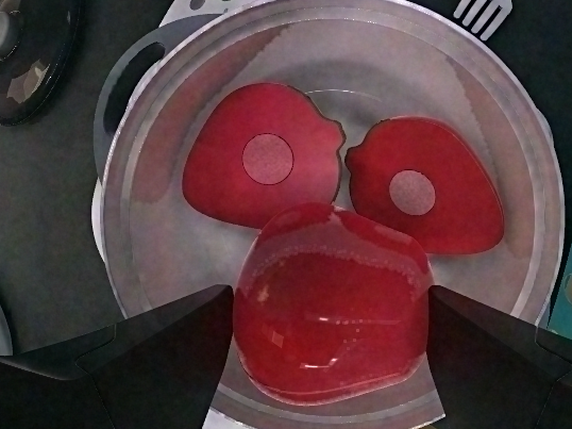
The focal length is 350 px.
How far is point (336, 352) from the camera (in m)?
0.07
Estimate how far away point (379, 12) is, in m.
0.07
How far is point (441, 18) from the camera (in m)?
0.07
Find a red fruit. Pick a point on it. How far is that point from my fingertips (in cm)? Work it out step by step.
Where the fingertips would meet: pixel (323, 307), depth ≈ 8.6 cm
Red fruit: pixel (350, 287), depth ≈ 7.4 cm
Ahead = object depth - fingertip depth = 7.4 - 8.6 = -1.2 cm
Right of the fingertips ≈ 0.6 cm
Down from the fingertips ≈ -0.8 cm
Total distance = √(ahead² + right² + down²) = √((-1.2)² + 0.6² + (-0.8)²) = 1.6 cm
